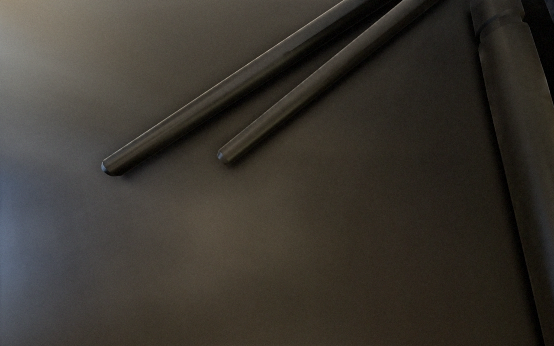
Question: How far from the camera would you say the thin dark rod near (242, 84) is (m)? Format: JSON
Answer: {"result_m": 0.073}

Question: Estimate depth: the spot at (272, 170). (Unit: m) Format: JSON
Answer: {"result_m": 0.068}

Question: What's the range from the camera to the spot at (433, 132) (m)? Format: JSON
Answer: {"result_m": 0.066}

